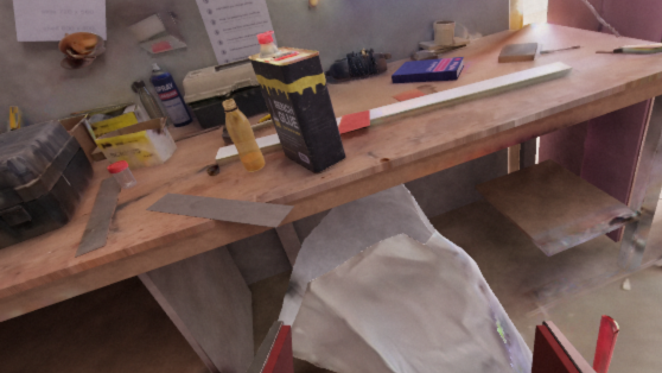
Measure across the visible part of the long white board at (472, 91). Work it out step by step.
Actual span ≈ 57.6 cm
Edges: (370, 118), (571, 66)
Span in the image = √((571 − 370)² + (118 − 66)²) = 208 px
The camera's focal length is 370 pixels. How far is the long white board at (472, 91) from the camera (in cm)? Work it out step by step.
Distance = focal length × actual span ÷ span in the image = 370 × 57.6 ÷ 208 = 102.5 cm
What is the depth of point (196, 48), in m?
1.234
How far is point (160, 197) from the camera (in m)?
0.875
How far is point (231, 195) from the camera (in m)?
0.824
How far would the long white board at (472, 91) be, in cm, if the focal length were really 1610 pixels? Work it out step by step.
Distance = focal length × actual span ÷ span in the image = 1610 × 57.6 ÷ 208 = 445.8 cm
